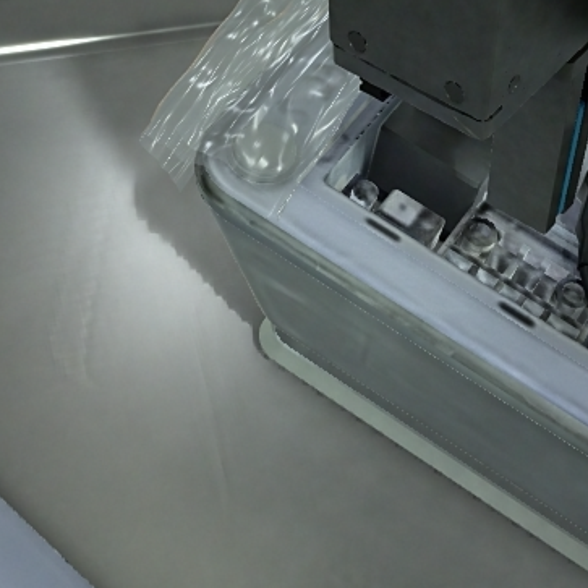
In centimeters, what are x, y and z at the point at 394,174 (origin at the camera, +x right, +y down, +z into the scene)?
(4.0, -4.8, 46.0)

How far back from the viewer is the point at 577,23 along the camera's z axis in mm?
258

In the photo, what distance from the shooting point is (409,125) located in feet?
1.46

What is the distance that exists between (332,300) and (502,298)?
62mm

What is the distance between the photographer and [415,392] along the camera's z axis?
441 mm

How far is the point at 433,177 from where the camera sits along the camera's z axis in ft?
1.46

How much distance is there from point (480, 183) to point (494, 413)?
0.09 metres

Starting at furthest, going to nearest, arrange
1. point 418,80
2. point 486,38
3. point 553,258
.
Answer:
point 553,258
point 418,80
point 486,38

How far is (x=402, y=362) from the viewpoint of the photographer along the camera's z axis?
1.399ft

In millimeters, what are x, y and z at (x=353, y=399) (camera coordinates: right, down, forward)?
(25, 45, 489)

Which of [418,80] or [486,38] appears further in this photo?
[418,80]

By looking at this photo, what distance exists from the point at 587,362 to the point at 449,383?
5.1 cm

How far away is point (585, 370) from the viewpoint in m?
0.39

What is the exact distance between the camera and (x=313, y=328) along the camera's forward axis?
45.3cm

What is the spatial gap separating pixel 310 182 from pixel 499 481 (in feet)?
0.52

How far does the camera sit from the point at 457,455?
0.48m

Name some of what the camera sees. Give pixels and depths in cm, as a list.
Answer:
- clear plastic wrap [240,99]: 40.5 cm

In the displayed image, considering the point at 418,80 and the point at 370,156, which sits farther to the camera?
the point at 370,156
